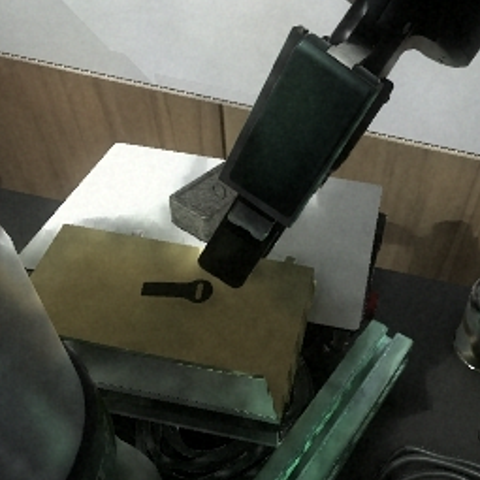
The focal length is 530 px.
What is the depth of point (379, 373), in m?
0.407
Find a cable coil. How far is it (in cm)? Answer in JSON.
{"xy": [471, 467], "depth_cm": 40.0}
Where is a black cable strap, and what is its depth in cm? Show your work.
Location: (179, 287)
Opposite edges: (141, 290), (212, 290)
Size in the image = 212 − 141 = 71 px
True size ≈ 5.4 cm
Depth = focal length × true size ÷ size in the image = 530 × 5.4 ÷ 71 = 40.3 cm
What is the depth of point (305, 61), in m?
0.160
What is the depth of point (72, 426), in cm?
19.1
